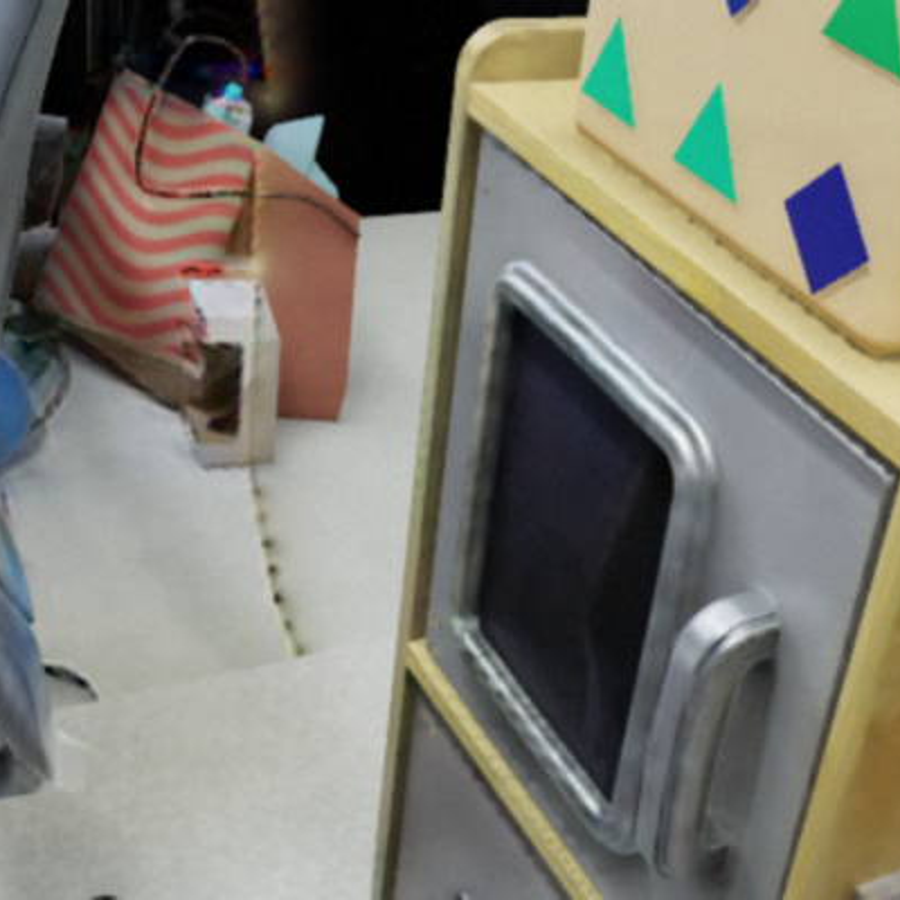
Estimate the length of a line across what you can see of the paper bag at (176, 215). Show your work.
True size ≈ 40.4 cm
Edge pixels: (76, 179), (355, 282)
Apparent size = √((355 - 76)² + (282 - 179)²) = 297 px
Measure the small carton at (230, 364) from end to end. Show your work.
True size ≈ 24.8 cm
Edge pixels: (228, 465), (233, 281)
Apparent size = √((233 - 228)² + (465 - 281)²) = 184 px
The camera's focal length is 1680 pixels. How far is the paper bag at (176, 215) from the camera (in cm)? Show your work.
Depth = focal length · true size / apparent size = 1680 · 40.4 / 297 = 228.5 cm
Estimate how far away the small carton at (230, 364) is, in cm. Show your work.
Depth = focal length · true size / apparent size = 1680 · 24.8 / 184 = 226.4 cm
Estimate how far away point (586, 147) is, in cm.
57.4
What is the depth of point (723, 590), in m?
0.520
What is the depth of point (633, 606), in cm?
56.9
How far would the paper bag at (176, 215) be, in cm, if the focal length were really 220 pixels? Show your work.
Depth = focal length · true size / apparent size = 220 · 40.4 / 297 = 29.9 cm
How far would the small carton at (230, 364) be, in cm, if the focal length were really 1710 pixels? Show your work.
Depth = focal length · true size / apparent size = 1710 · 24.8 / 184 = 230.5 cm
